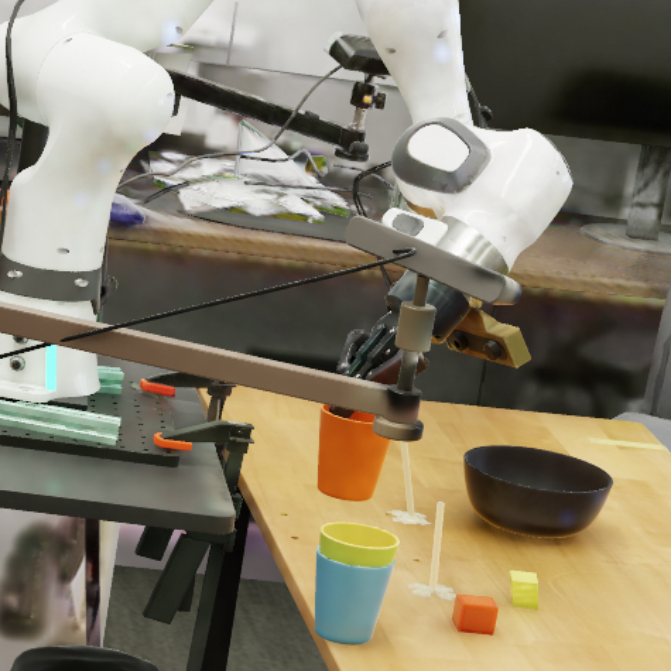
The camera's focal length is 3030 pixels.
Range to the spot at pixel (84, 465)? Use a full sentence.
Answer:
Seen from the camera, the spot at pixel (84, 465) lies at a depth of 3.20 m.
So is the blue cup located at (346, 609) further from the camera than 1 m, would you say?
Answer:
yes
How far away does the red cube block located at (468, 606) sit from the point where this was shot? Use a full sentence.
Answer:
The scene depth at the red cube block located at (468, 606) is 3.00 m.
